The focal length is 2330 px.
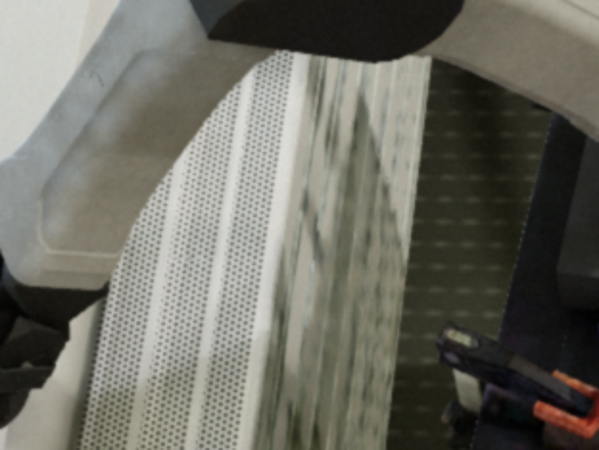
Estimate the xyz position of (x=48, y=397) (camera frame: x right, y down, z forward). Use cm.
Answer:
(-16.3, 11.2, 151.7)

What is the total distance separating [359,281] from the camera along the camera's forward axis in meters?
1.885

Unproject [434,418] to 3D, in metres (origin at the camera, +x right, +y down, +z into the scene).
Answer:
(0.125, 0.180, 2.202)

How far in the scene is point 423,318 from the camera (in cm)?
225.8

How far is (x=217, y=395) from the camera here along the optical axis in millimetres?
1556

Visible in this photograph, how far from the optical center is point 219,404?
155.2 centimetres

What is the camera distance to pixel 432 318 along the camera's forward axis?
7.403ft

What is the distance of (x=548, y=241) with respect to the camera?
55.95 inches

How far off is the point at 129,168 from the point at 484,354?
327mm

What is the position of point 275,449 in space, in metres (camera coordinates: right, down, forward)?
(-0.017, 0.153, 1.607)

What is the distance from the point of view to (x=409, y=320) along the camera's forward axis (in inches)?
88.96

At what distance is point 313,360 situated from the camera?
5.662 feet

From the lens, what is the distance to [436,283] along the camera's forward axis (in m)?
2.275
